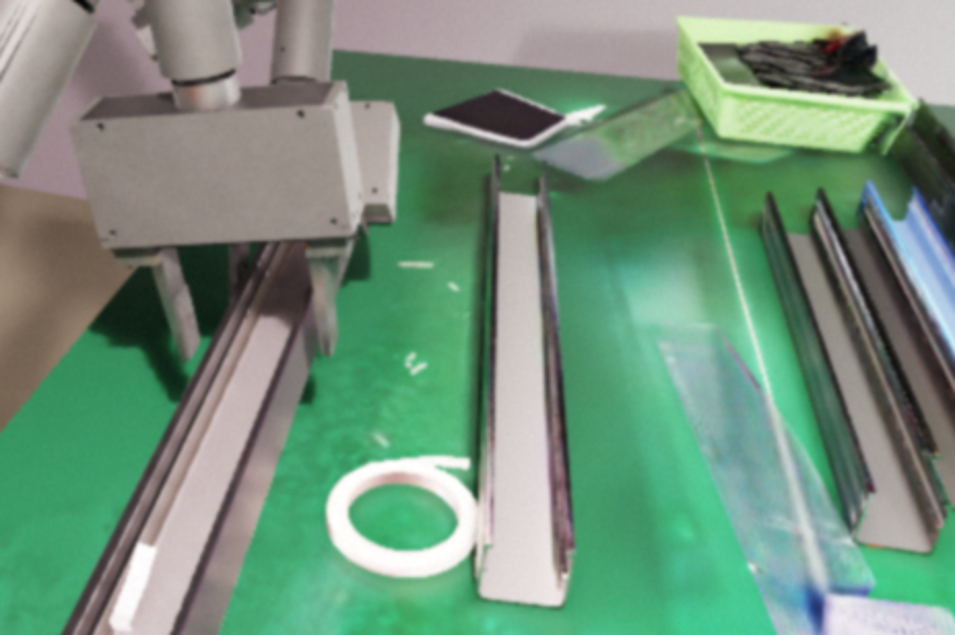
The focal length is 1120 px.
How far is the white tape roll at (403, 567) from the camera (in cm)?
75.9
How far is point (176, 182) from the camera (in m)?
0.658
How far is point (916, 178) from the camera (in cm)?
138.3
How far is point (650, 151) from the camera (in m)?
1.395
